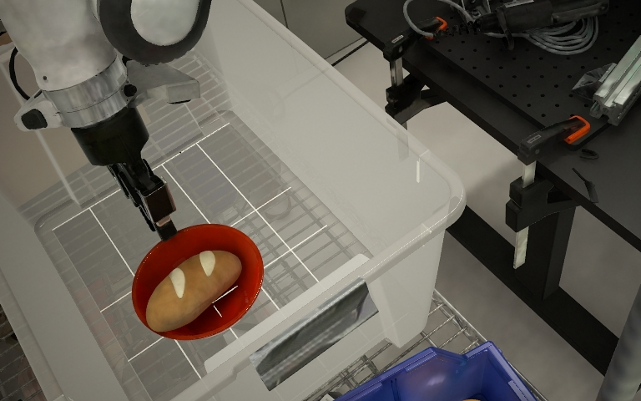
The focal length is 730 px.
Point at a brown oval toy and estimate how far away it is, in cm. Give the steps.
Pixel: (165, 311)
Endpoints: (149, 326), (230, 252)
Apparent size = sqrt((230 - 149)**2 + (326 - 252)**2) = 110 px
True size ~ 13.4 cm
Depth = focal length * true size / apparent size = 730 * 13.4 / 110 = 88.9 cm
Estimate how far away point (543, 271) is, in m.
1.464
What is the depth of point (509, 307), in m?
1.628
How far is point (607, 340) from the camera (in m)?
1.471
